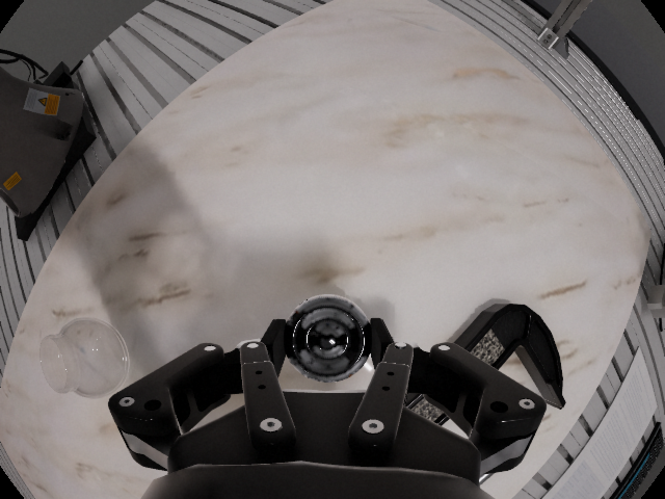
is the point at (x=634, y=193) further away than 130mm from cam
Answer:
Yes
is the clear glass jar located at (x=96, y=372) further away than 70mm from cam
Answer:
Yes
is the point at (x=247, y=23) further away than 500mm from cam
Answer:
No
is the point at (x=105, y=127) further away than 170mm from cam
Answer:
Yes
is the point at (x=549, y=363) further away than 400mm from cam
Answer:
No
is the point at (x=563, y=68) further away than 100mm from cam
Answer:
Yes
